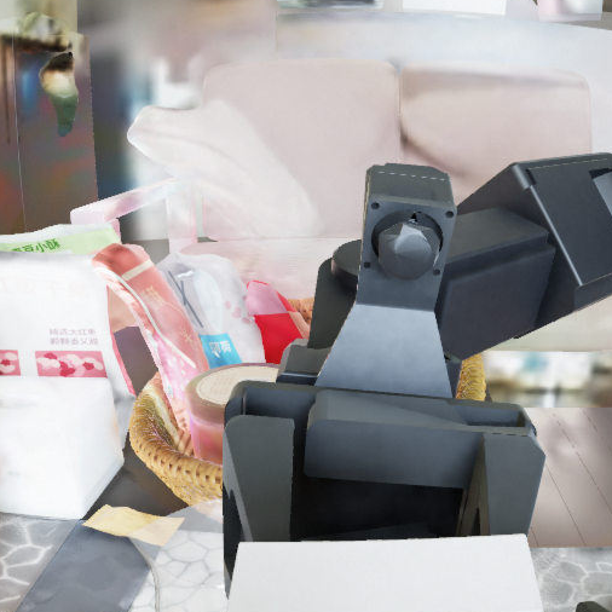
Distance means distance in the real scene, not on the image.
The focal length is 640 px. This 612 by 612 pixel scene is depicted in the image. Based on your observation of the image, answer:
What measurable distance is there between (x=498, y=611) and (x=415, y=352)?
0.395ft

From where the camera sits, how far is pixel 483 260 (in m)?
0.346

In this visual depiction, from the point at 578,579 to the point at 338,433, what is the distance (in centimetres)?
33.4

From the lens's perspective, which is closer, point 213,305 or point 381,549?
point 381,549

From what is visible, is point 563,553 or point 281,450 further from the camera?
point 563,553

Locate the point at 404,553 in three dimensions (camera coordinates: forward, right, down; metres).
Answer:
(0.102, 0.017, 0.042)

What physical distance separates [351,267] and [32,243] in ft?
1.742

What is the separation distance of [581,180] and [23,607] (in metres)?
0.507

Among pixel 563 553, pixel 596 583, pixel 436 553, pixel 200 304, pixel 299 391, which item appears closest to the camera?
pixel 436 553

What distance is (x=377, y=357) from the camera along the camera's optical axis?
0.676 feet

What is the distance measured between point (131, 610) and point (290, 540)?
272mm

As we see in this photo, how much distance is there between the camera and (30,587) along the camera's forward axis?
0.426 metres

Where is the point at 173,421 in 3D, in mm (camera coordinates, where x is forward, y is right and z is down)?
(598, -128, 108)

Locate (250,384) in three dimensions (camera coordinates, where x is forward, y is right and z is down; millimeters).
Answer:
(208, -18, 25)

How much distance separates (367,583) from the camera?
3.83 inches

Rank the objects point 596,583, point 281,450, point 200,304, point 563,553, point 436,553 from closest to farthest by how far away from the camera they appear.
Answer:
1. point 436,553
2. point 281,450
3. point 596,583
4. point 563,553
5. point 200,304

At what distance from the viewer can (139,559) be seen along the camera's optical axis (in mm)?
461

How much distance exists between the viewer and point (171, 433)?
1.919 feet

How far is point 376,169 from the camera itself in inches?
7.46

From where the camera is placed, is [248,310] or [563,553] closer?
[563,553]

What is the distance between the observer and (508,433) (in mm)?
183

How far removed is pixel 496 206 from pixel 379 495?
262 mm

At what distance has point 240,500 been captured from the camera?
0.530 ft
